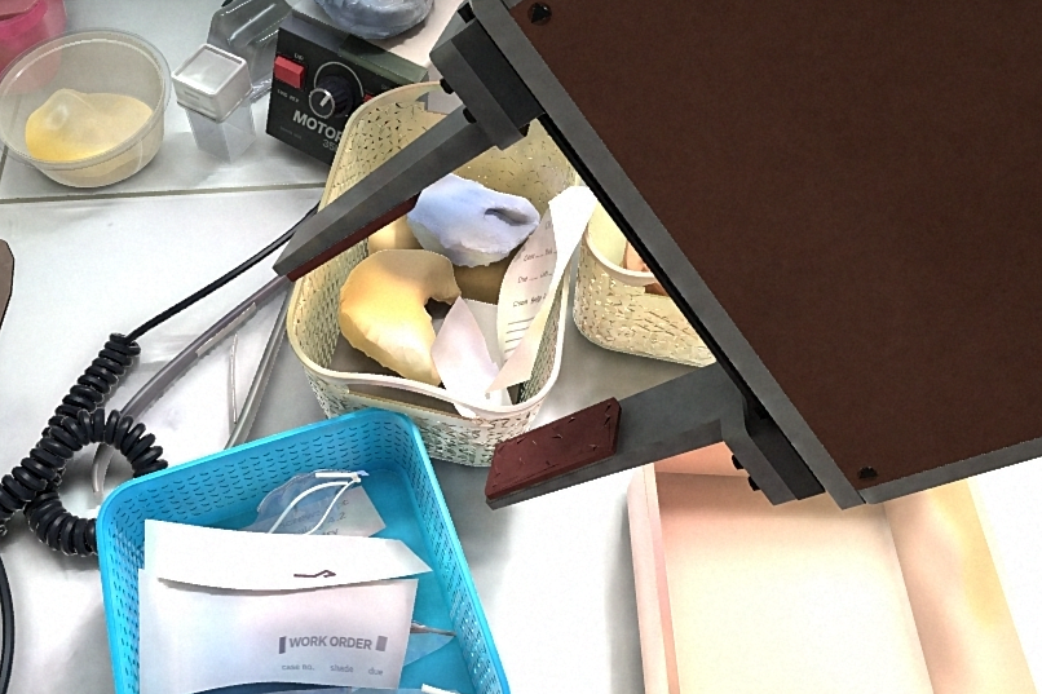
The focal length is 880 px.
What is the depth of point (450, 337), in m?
0.405
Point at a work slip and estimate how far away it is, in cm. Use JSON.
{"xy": [530, 291], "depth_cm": 42.0}
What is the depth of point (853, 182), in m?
0.167
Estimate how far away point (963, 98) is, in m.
0.155
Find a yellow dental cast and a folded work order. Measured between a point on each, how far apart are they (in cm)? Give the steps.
Yellow dental cast: pixel (396, 343), depth ≈ 38.5 cm
Folded work order: pixel (274, 599), depth ≈ 34.4 cm
Offset across the image ≈ 10.7 cm
Depth offset = 38.5 - 34.4 = 4.1 cm
Distance = √(offset across the image² + depth offset²) = √(10.7² + 4.1²) = 11.5 cm
